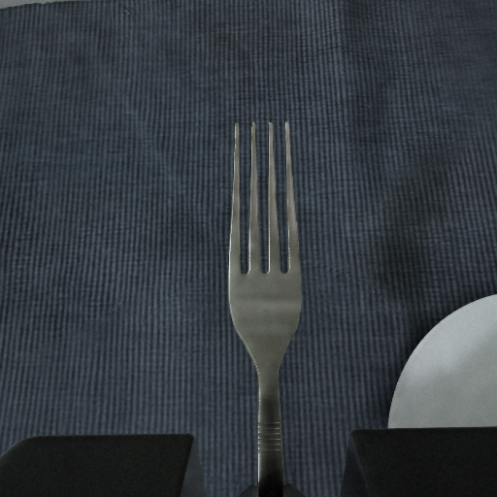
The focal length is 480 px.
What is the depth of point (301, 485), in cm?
21.0
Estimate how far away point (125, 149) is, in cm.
26.0
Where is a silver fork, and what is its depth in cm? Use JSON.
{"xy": [256, 309], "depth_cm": 16.3}
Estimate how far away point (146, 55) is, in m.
0.277
